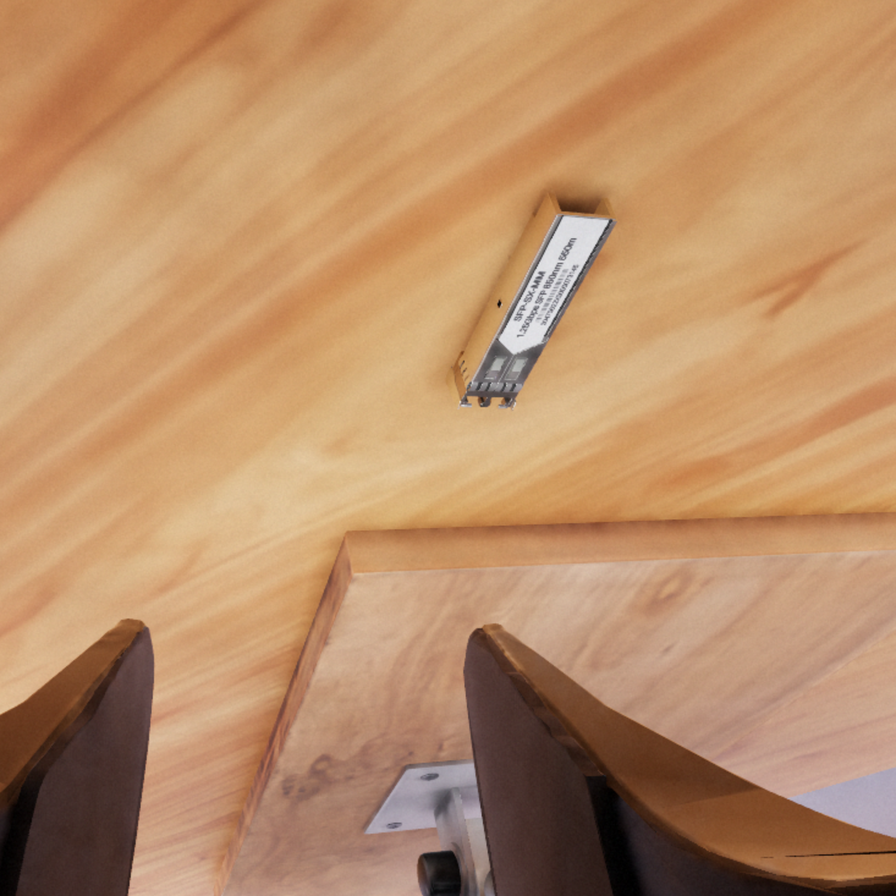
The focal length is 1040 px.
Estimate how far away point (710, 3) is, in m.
0.169
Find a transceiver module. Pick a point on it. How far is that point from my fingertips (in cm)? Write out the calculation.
Where the fingertips would meet: pixel (308, 609), depth: about 14.2 cm
Transceiver module: pixel (540, 293), depth: about 21.1 cm
Ahead = object depth - fingertip depth = 21.1 - 14.2 = 6.9 cm
Right of the fingertips: about 4.7 cm
Down from the fingertips: about -6.1 cm
Straight-line distance = sqrt(ahead^2 + right^2 + down^2) = sqrt(6.9^2 + 4.7^2 + (-6.1)^2) = 10.3 cm
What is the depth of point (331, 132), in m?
0.181
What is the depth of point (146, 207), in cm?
19.0
